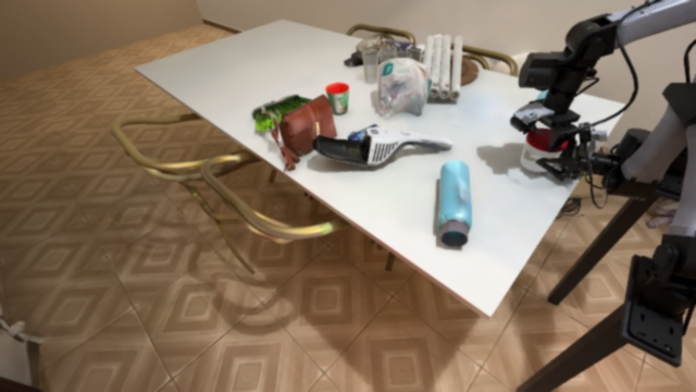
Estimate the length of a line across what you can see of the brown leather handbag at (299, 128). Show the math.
Real span ≈ 20.8 cm
Edges: (274, 138), (332, 116)
Span in the image = √((332 − 274)² + (138 − 116)²) = 62 px
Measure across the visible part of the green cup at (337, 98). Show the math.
Real span ≈ 12.1 cm
Edges: (337, 82), (337, 115)
Span in the image = 115 − 82 = 33 px
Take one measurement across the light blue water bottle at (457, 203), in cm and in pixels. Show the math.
Real span ≈ 7.1 cm
Edges: (439, 203), (471, 203)
Span in the image = 471 − 439 = 32 px
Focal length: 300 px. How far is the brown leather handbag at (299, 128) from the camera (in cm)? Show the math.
Distance from the camera = focal length × real span ÷ span in the image = 300 × 20.8 ÷ 62 = 100.6 cm
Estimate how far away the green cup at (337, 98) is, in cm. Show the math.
Distance from the camera = focal length × real span ÷ span in the image = 300 × 12.1 ÷ 33 = 110.0 cm
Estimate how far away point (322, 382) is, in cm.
116.9
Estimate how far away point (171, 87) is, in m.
1.414
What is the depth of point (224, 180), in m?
2.070
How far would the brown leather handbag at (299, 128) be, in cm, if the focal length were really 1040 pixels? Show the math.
Distance from the camera = focal length × real span ÷ span in the image = 1040 × 20.8 ÷ 62 = 348.9 cm
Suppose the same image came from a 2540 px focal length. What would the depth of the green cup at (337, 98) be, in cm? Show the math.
Distance from the camera = focal length × real span ÷ span in the image = 2540 × 12.1 ÷ 33 = 931.3 cm
